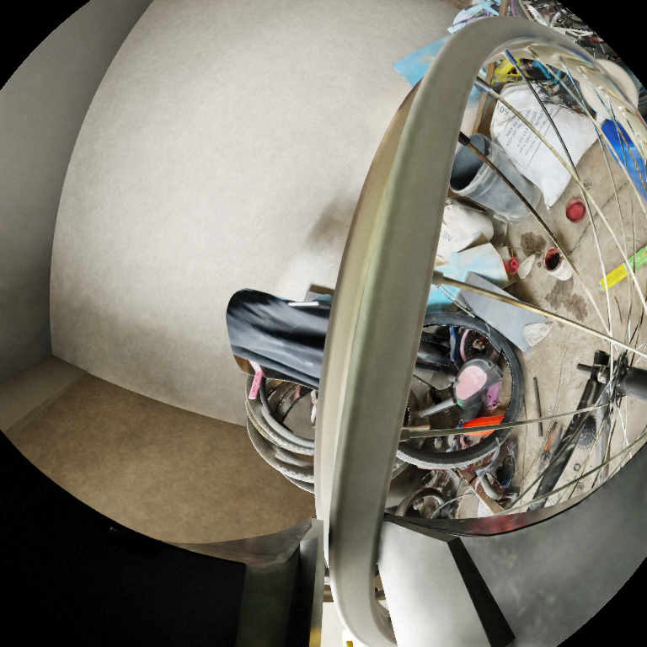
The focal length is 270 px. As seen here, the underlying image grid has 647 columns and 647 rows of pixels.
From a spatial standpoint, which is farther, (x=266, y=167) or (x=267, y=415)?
(x=266, y=167)

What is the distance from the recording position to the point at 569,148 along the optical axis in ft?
1.839

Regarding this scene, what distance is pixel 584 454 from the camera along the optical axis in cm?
49.2

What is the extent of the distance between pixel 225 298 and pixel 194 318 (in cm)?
22.4

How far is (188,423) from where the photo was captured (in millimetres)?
1449

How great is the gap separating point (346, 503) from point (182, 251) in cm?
154.6

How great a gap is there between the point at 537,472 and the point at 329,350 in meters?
1.059

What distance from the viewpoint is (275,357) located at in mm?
898

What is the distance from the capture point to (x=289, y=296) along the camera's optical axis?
1.420 m

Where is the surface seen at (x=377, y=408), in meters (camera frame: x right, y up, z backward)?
(0.011, -0.017, -0.052)

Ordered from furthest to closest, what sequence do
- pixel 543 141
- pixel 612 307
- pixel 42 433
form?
pixel 42 433 > pixel 612 307 > pixel 543 141

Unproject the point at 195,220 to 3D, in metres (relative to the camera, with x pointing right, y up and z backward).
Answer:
(-0.686, 0.551, -1.286)

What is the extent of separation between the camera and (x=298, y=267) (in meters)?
1.386

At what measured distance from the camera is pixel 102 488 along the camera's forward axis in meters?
0.807

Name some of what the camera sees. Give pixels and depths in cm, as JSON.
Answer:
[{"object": "black tyre", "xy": [409, 455], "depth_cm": 82.6}, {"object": "bicycle", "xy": [363, 397], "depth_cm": 5.1}]

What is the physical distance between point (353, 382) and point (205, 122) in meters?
1.708

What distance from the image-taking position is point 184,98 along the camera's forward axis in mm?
1085

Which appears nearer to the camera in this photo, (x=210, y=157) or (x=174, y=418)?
(x=210, y=157)
